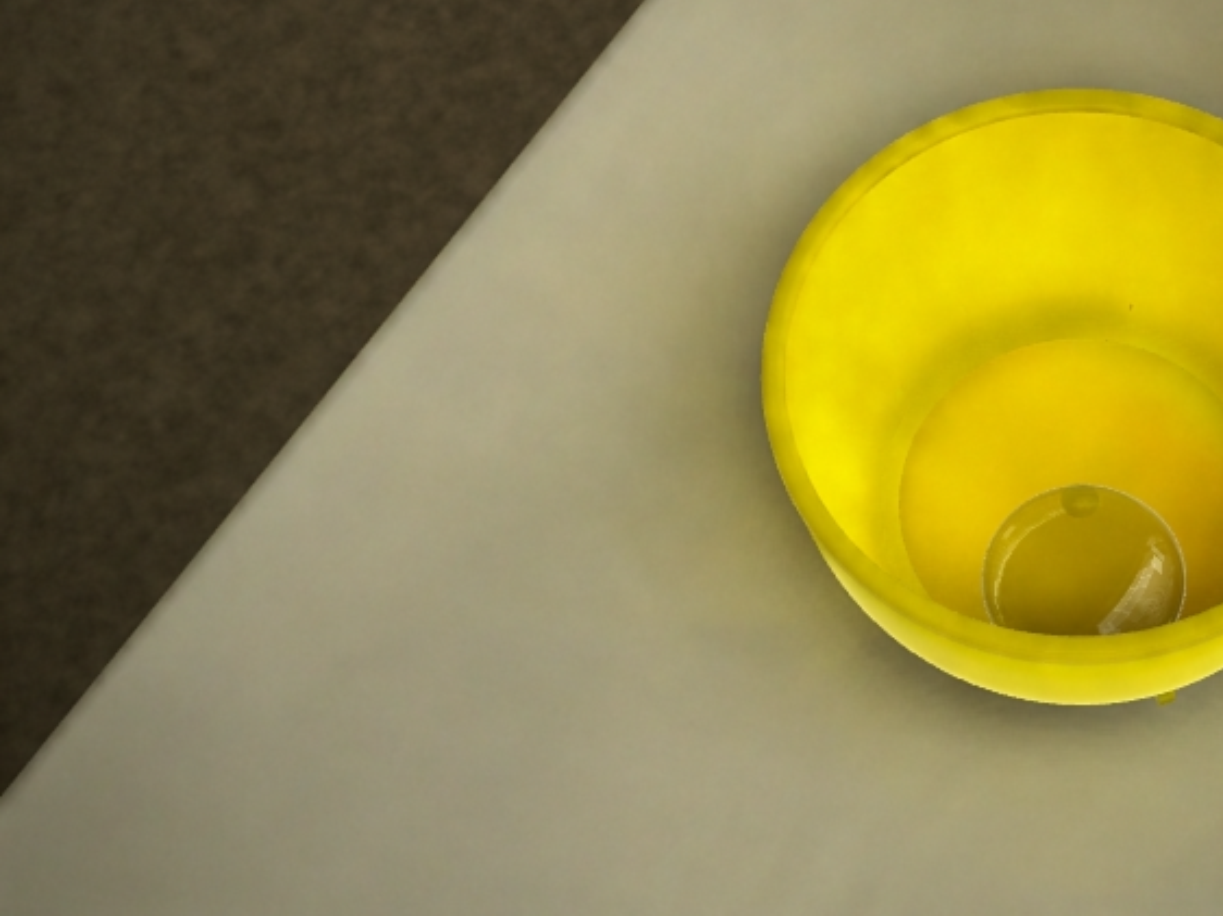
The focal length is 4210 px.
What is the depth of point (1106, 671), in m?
0.381
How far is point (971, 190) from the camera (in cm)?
41.4
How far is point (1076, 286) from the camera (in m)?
0.425
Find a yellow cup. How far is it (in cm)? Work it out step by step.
Pixel: (1217, 320)
Endpoints: (934, 665), (1209, 115)
Size in the image = √((1209 − 934)² + (665 − 115)²) = 615 px
Actual size ≈ 5.9 cm
Depth = focal length × actual size ÷ size in the image = 4210 × 5.9 ÷ 615 = 40.4 cm
